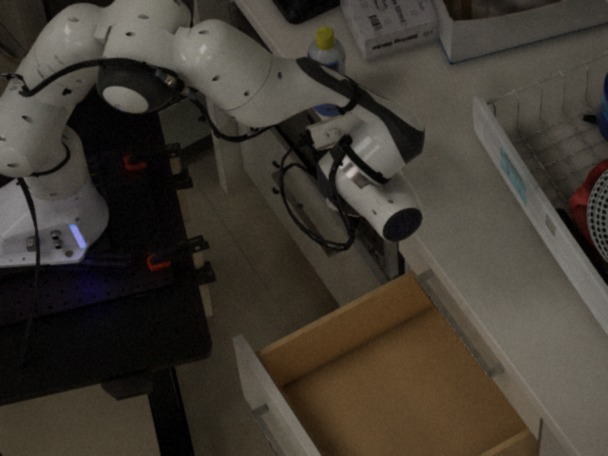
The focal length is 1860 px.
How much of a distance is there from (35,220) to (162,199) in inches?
12.79

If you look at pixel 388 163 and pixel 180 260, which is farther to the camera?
pixel 180 260

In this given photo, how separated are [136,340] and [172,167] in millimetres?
365

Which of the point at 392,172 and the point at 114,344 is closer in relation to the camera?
the point at 392,172

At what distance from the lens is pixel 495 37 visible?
10.897 ft

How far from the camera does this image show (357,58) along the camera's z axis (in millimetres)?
3389

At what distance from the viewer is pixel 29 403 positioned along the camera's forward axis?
4.019 metres

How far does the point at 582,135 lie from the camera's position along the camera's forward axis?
10.716 ft

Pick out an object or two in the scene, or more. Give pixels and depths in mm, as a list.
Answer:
- dinner plate (597,195): 3086 mm
- white dish rack (540,211): 3056 mm

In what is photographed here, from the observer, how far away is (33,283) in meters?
3.199

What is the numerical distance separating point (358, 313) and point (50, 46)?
0.931 meters

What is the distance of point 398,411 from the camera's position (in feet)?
11.212

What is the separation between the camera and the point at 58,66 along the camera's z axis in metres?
2.729

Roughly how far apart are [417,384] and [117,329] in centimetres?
61.3

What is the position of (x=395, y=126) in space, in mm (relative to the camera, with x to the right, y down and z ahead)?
(138, -153, 2804)

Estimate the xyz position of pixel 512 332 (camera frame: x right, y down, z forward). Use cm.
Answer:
(34.3, 17.3, 305.9)

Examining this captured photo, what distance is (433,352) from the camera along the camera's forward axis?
3480 mm

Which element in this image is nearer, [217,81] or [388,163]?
[217,81]
